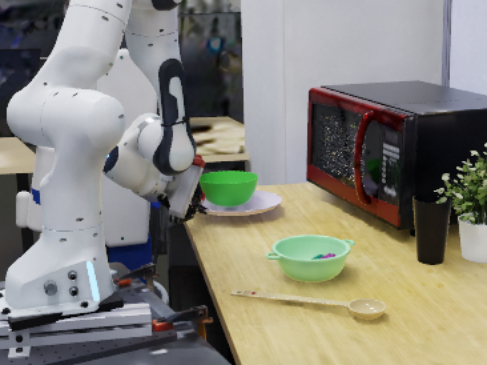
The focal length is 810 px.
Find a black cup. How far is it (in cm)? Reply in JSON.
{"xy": [434, 229], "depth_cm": 163.7}
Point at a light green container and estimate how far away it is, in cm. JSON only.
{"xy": [305, 248], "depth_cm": 170.0}
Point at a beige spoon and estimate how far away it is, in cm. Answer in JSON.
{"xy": [378, 307], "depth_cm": 143.9}
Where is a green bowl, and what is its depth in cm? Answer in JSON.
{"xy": [220, 191], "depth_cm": 203.5}
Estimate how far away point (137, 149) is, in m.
1.792
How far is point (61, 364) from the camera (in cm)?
136.8
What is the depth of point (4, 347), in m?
1.414
